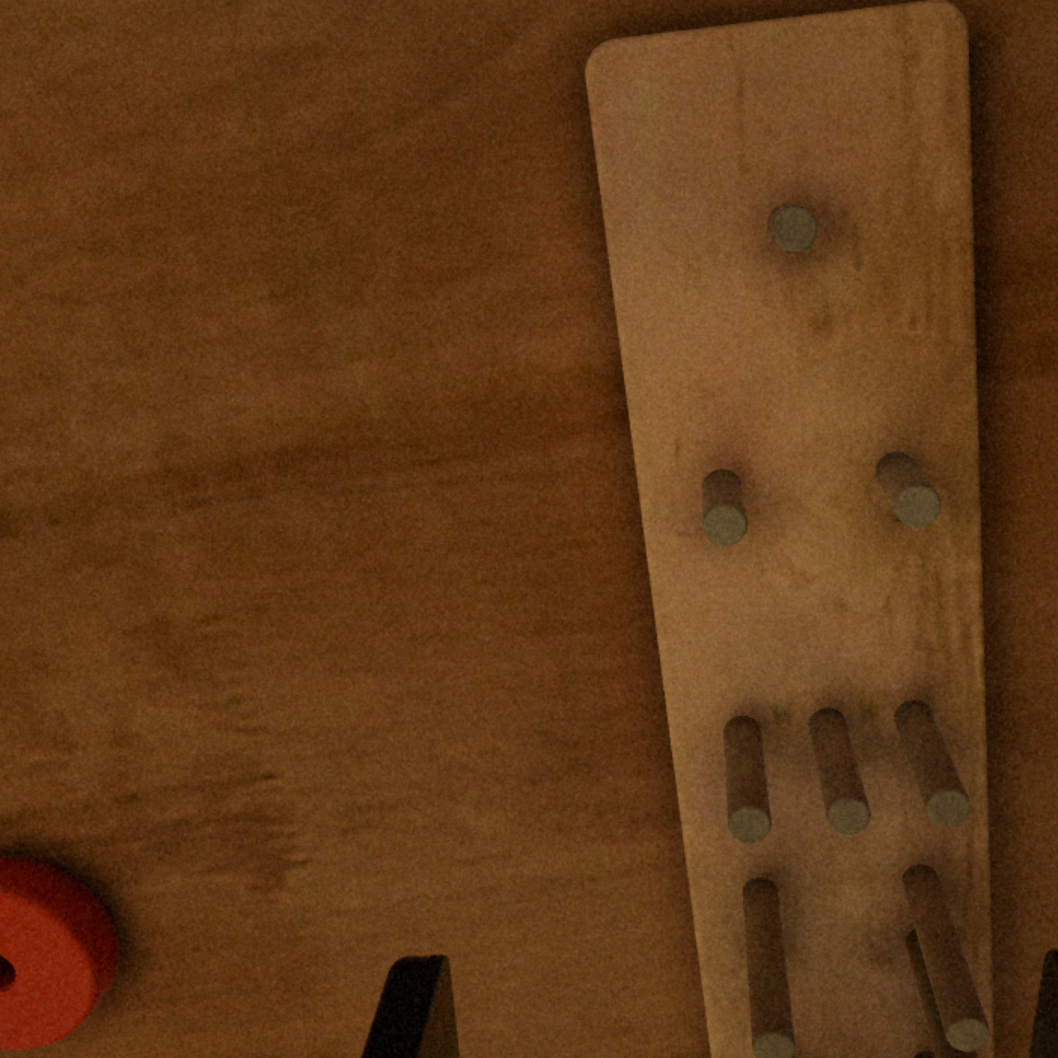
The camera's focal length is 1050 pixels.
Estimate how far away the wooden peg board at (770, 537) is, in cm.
16.2
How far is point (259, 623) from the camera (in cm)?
18.1
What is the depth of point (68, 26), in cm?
15.2
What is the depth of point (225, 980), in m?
0.204
